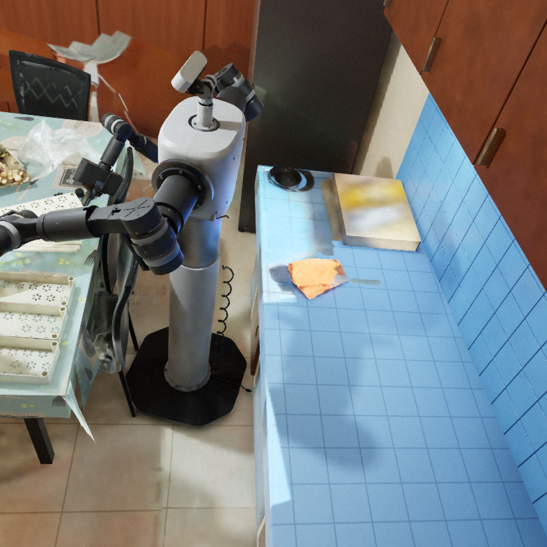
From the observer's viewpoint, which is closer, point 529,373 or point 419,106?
point 529,373

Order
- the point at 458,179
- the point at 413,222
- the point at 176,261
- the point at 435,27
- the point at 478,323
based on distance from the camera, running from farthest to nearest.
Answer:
the point at 413,222 > the point at 458,179 > the point at 478,323 > the point at 435,27 > the point at 176,261

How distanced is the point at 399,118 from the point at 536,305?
4.295 feet

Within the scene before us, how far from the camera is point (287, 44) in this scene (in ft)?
8.238

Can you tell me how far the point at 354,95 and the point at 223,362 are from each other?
1.447 m

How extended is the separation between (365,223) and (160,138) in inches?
39.29

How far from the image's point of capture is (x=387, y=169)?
8.882 feet

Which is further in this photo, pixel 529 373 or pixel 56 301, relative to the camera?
pixel 56 301

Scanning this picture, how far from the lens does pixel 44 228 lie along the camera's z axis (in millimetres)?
1402

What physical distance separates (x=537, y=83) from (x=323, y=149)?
182.8cm

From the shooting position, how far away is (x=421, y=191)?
231.7cm

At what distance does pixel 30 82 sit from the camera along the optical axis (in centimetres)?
268.2

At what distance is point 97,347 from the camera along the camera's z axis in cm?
207.4

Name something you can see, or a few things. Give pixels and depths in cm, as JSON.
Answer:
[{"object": "orange cloth", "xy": [328, 277], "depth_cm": 204.7}, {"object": "crumpled clear plastic wrap", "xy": [35, 152], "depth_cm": 227.8}, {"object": "rectangular block", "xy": [358, 206], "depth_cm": 230.5}, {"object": "white tray", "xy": [14, 326], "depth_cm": 178.1}]

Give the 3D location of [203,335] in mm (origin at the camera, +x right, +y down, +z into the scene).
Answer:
(-285, 253, 2232)

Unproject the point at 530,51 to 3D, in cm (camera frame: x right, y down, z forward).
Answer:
(54.9, -47.3, 115.8)

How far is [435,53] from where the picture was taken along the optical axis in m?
1.562

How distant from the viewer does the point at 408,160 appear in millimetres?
2451
